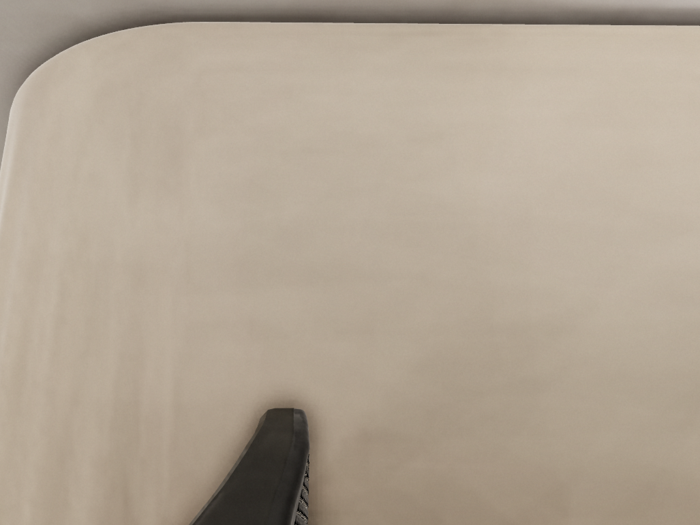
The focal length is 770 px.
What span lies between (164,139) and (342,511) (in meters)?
0.076

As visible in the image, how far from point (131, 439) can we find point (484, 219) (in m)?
0.074

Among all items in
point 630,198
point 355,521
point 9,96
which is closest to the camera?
point 355,521

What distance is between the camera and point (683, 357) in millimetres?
138

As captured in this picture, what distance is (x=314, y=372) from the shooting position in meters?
0.133

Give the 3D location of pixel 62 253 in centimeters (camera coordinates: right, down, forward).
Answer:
(-5.4, -0.2, 14.4)

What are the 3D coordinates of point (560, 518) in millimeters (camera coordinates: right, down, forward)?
(34, 42, 126)

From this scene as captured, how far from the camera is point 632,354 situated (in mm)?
137

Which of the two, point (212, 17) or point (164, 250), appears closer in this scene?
point (164, 250)

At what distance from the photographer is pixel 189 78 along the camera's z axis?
153 millimetres

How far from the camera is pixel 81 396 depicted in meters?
0.133

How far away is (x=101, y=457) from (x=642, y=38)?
13.4 cm

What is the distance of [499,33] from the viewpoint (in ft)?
0.528

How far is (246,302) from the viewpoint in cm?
13.7

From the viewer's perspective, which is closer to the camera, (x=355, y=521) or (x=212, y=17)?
(x=355, y=521)

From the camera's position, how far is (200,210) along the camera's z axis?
14.3 cm

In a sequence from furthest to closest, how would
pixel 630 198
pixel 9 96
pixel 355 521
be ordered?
pixel 9 96
pixel 630 198
pixel 355 521

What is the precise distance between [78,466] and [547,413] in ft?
0.261

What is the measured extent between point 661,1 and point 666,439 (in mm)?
92

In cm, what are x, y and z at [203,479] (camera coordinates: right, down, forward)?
(-2.4, 3.5, 12.5)

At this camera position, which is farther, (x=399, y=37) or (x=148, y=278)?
(x=399, y=37)

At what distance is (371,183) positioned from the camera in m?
0.147
